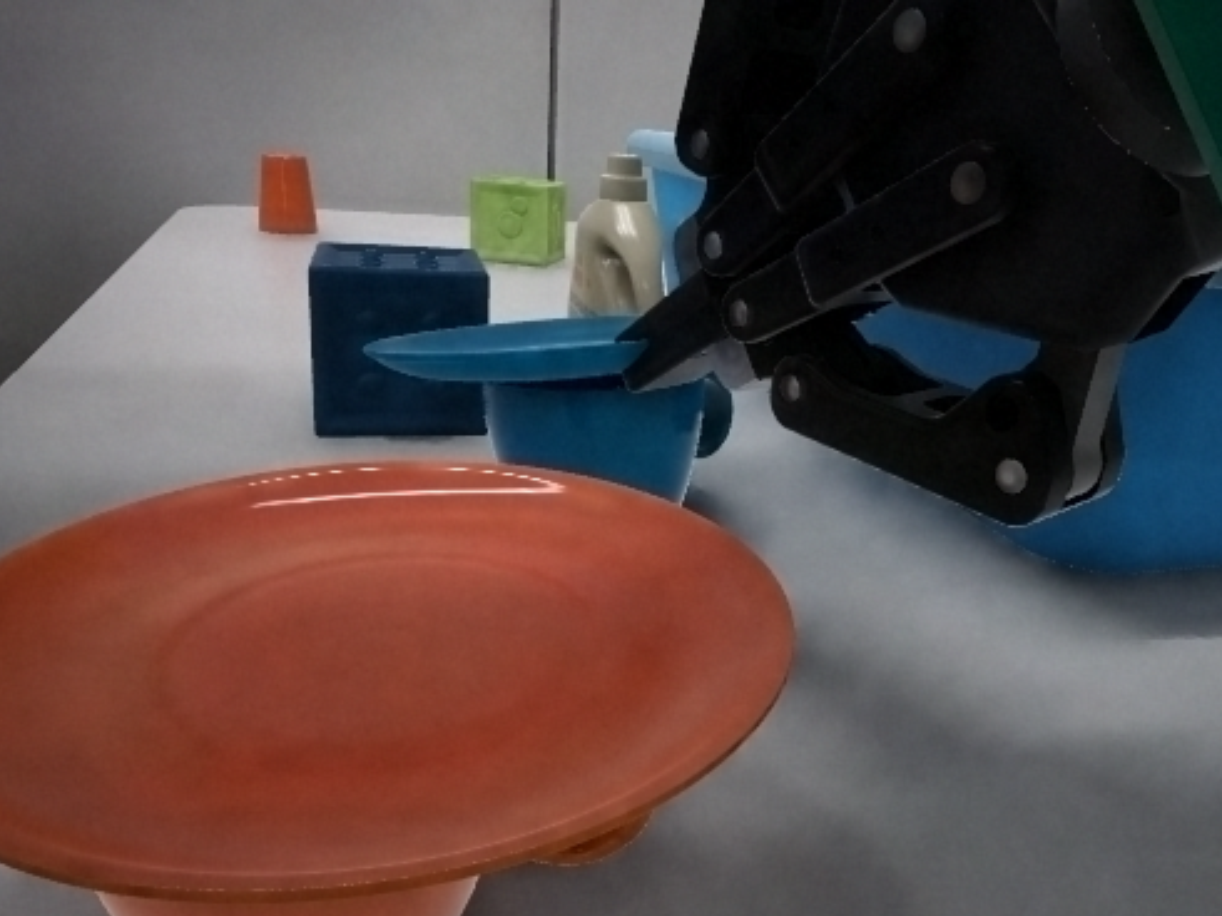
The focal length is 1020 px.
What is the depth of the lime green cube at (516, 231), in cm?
72.3
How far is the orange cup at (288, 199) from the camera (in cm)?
71.0
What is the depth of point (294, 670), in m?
0.117
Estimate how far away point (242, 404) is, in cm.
35.6
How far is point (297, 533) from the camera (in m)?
0.151
